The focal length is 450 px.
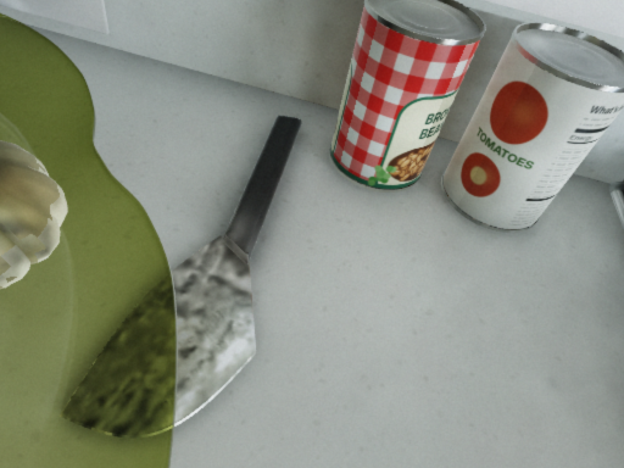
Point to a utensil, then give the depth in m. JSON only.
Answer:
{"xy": [221, 319], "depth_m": 0.224}

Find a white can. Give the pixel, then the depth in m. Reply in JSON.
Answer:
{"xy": [567, 100], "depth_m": 0.236}

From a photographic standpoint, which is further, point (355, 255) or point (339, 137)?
point (339, 137)

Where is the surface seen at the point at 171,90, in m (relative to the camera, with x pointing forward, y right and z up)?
(0.358, -0.112, 0.114)

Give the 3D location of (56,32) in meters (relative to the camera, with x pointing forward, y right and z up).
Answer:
(0.387, -0.218, 0.172)

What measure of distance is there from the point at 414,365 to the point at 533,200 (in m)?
0.139

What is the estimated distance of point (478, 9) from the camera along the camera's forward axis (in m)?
0.304

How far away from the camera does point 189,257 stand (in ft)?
0.809

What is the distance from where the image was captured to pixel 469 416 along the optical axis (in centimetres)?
21.4

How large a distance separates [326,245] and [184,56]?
219mm

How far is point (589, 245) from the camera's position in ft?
1.030

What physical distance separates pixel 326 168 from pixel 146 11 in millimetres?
193

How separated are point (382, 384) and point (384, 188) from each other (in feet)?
0.470

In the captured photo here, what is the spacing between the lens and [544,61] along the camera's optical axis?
24.2 cm

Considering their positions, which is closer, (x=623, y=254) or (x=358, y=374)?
(x=358, y=374)

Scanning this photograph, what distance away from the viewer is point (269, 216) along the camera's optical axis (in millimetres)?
282

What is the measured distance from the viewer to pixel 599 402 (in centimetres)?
23.0

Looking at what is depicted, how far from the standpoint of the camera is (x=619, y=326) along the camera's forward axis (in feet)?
0.879

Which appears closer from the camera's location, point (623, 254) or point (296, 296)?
point (296, 296)
